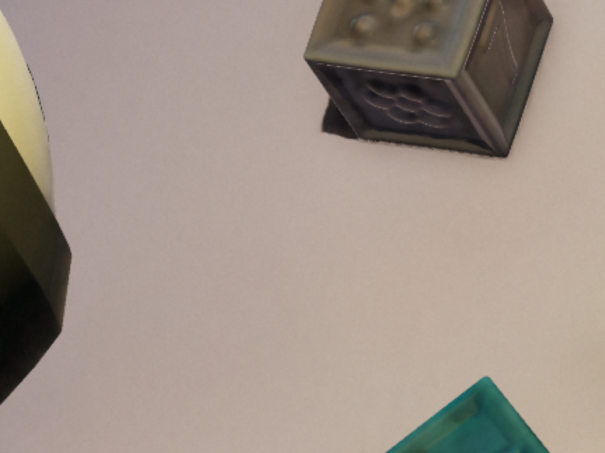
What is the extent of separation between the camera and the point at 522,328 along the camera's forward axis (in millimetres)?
1159

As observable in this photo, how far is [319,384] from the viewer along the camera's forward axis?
1177 mm

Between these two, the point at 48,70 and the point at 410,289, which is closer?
the point at 410,289

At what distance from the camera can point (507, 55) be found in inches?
46.51

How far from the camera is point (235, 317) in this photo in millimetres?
1201

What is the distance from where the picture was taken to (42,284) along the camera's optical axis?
0.50m

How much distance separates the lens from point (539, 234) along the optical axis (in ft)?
3.85

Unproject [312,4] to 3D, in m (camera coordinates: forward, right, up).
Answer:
(1.251, 0.003, 0.075)

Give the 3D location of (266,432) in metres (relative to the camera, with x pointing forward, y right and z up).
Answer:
(1.175, -0.012, -0.066)

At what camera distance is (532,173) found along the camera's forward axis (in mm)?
1186

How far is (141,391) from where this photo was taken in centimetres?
120.0

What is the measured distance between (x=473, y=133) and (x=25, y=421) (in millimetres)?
176

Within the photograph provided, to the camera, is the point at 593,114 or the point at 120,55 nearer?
the point at 593,114

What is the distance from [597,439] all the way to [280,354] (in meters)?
0.12

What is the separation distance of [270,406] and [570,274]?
105 mm

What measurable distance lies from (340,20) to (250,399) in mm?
125
